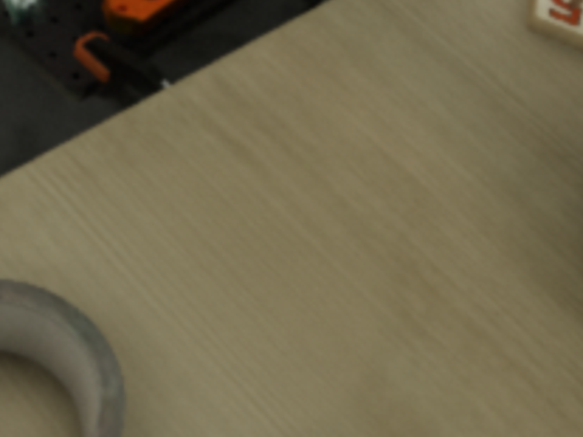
the orange bar @ column 122, row 9 depth (from camera) - 23.5 in
the grey duct tape roll @ column 99, row 390 distance from viewpoint - 10.8 in
pixel column 83, row 201 distance to camera - 14.7 in
nearest to cam (pixel column 502, row 181|pixel column 426, row 390) - pixel column 426, row 390
depth of pixel column 271, row 162 - 16.8 in
